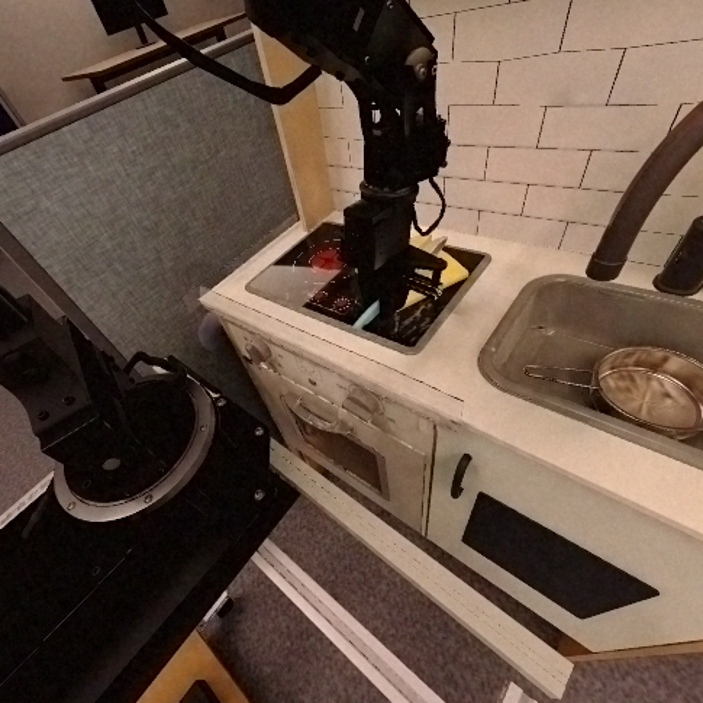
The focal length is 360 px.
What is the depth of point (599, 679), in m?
0.635
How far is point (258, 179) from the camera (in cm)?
61.9
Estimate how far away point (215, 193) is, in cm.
56.9
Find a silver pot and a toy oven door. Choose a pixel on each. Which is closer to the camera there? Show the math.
Silver pot: pixel (626, 383), depth ≈ 36.5 cm
Toy oven door: pixel (302, 421), depth ≈ 65.2 cm
Depths: 36.5 < 65.2
Closer: silver pot
